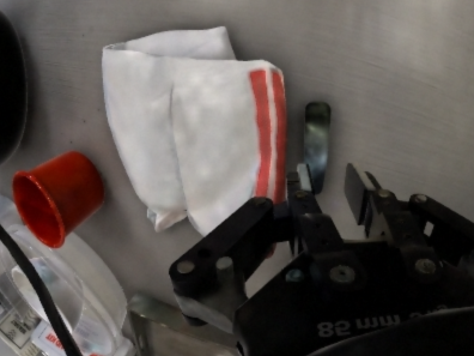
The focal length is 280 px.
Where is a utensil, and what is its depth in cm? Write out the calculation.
Position in the image: (311, 130)
Edges: (304, 149), (327, 149)
Apparent span = 327 − 304 = 23 px
Physical span ≈ 1.8 cm
Distance = focal length × physical span ÷ apparent span = 280 × 1.8 ÷ 23 = 21.9 cm
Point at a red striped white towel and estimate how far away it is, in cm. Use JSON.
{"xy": [174, 160], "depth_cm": 22.8}
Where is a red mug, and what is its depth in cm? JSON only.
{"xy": [74, 193], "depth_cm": 23.6}
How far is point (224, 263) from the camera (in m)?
0.084
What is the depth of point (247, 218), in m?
0.107
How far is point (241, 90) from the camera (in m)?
0.189
